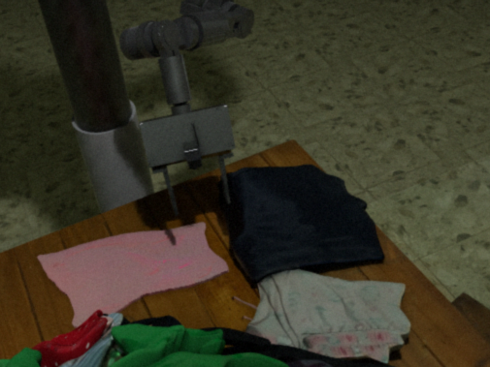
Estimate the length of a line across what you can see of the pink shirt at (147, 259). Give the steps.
True size ~ 30.6 cm
Edges: (60, 290), (205, 239)
Size in the image = sqrt((205 - 60)**2 + (290 - 239)**2) = 154 px
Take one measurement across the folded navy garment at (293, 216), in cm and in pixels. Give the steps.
True size ~ 28.9 cm
Edges: (227, 229), (366, 203)
Size in the image = sqrt((366 - 227)**2 + (229 - 203)**2) = 141 px
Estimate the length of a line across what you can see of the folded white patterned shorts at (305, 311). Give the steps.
True size ~ 29.0 cm
Edges: (246, 304), (410, 326)
Size in the image = sqrt((410 - 246)**2 + (326 - 304)**2) = 165 px
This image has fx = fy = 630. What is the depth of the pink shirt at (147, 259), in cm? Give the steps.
Distance from the camera = focal length * true size / size in the image = 630 * 30.6 / 154 = 125.2 cm
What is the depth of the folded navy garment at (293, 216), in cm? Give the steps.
Distance from the camera = focal length * true size / size in the image = 630 * 28.9 / 141 = 129.1 cm
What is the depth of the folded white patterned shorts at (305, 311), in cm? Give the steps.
Distance from the camera = focal length * true size / size in the image = 630 * 29.0 / 165 = 110.7 cm
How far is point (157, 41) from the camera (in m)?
1.121
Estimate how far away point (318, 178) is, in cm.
133.9
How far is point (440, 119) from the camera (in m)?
2.813
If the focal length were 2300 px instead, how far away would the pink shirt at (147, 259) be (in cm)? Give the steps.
Distance from the camera = focal length * true size / size in the image = 2300 * 30.6 / 154 = 457.0 cm
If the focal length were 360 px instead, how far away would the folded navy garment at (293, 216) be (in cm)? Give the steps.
Distance from the camera = focal length * true size / size in the image = 360 * 28.9 / 141 = 73.8 cm
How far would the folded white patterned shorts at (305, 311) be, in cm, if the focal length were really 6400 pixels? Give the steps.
Distance from the camera = focal length * true size / size in the image = 6400 * 29.0 / 165 = 1124.8 cm
